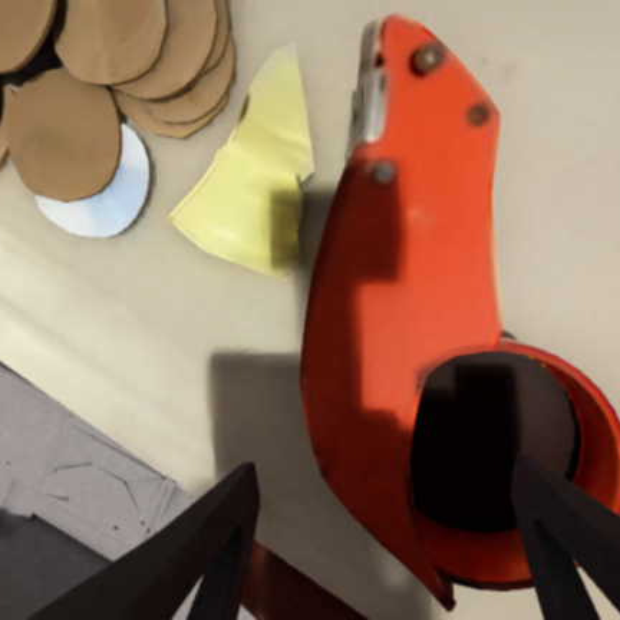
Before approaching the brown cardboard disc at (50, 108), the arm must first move 0.143 m left and 0.093 m up.
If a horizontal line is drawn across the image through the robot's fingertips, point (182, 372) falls above it.
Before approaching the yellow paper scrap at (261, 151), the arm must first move 0.047 m left and 0.077 m up.
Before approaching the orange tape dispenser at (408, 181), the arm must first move 0.007 m right and 0.070 m up.
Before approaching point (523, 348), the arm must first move 0.040 m right and 0.026 m up.
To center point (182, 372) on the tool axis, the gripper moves 0.088 m left and 0.016 m down.
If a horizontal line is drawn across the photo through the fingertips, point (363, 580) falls below it.
